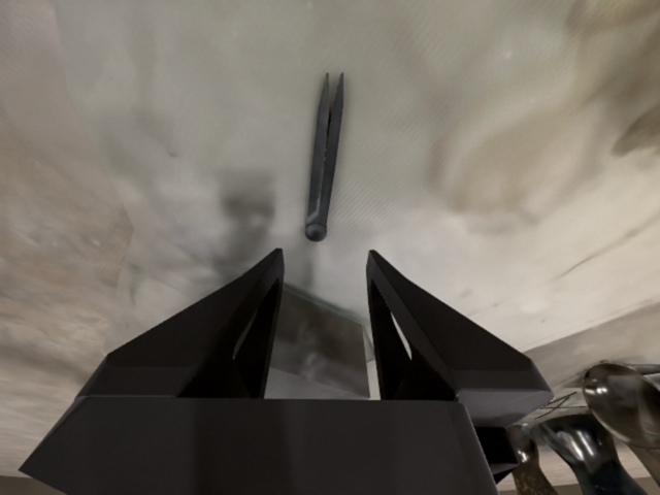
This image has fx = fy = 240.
Prompt: gripper axis vs the dark grey dividers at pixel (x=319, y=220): inside 2.4 centimetres?
Response: no

Prompt: Where does the spot at pixel (x=39, y=124) sit, left or right, with respect to the gripper?
Response: Should be left.

Prompt: Determine whether the spot at pixel (x=127, y=57) is positioned to the right of the gripper in the frame.
Response: no

